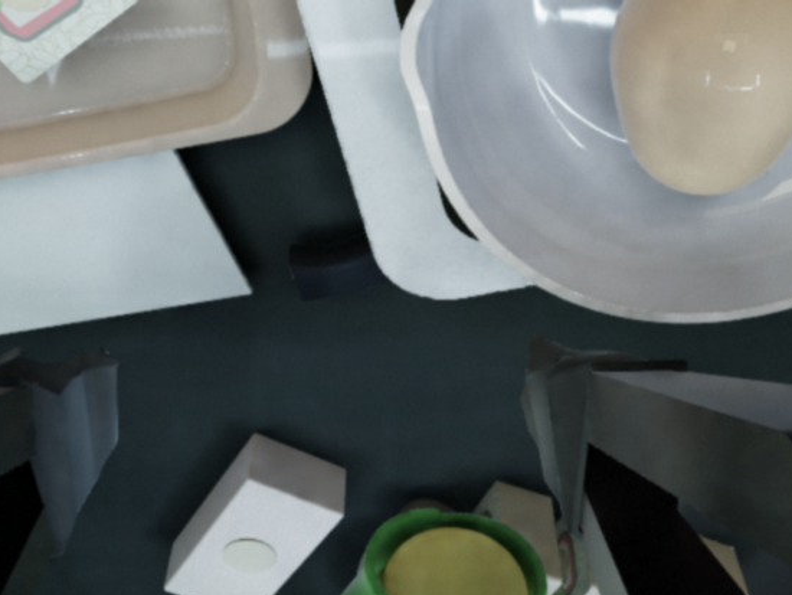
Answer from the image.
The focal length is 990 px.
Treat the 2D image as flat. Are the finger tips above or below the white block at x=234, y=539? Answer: Above
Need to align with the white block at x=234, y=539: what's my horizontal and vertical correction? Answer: Left by 3.8 centimeters, down by 14.3 centimeters
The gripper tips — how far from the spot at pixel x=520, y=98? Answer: Approximately 8.9 centimeters
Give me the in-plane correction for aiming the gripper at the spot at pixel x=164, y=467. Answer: Left by 6.4 centimeters, down by 12.7 centimeters
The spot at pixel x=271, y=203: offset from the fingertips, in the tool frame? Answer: Left by 1.9 centimeters, down by 1.9 centimeters, forward by 13.1 centimeters
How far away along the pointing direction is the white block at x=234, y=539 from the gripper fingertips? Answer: Approximately 14.1 centimeters
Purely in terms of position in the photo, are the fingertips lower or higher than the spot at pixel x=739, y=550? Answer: Higher
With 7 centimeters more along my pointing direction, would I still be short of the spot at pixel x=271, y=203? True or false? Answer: True
